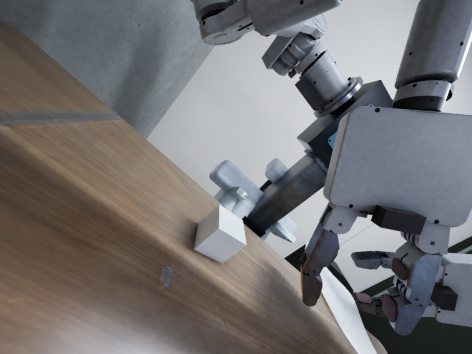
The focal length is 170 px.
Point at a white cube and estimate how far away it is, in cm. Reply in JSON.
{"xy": [218, 238], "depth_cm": 28.8}
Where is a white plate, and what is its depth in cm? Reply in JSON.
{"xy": [338, 304], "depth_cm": 38.1}
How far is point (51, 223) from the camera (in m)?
0.18
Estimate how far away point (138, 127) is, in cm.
105.0
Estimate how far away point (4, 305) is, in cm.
12.5
